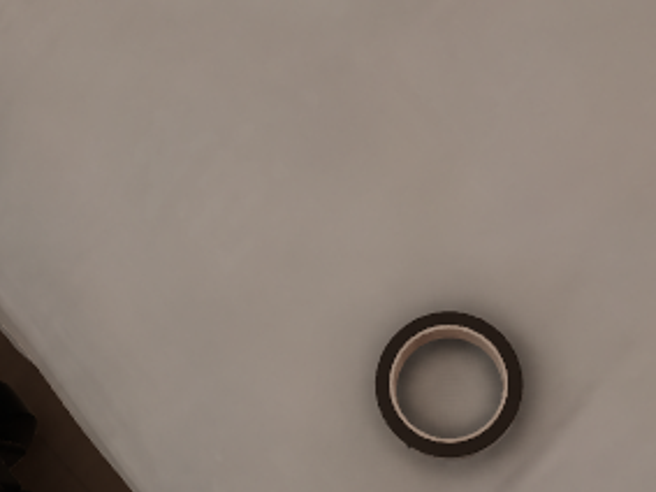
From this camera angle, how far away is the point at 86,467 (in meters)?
0.918

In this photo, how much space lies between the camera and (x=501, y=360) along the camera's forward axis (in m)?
0.321

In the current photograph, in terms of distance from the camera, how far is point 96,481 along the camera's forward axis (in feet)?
2.993

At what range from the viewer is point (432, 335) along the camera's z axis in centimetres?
33.5

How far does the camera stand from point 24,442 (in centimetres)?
88.3
